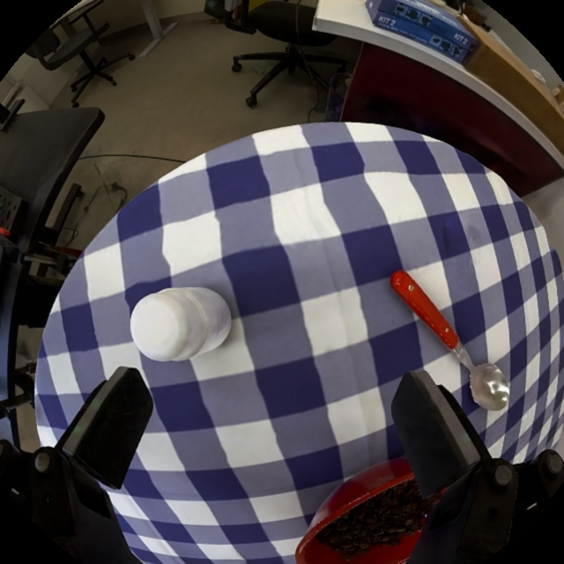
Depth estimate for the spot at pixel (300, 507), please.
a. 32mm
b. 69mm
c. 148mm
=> c. 148mm
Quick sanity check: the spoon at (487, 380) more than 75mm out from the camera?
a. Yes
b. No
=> a. Yes
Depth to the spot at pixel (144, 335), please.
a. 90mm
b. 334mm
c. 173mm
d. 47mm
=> a. 90mm
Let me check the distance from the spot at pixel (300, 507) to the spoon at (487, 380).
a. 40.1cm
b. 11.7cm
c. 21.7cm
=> c. 21.7cm
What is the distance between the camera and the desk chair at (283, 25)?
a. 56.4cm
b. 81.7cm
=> a. 56.4cm
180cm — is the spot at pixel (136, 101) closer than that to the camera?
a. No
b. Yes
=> b. Yes
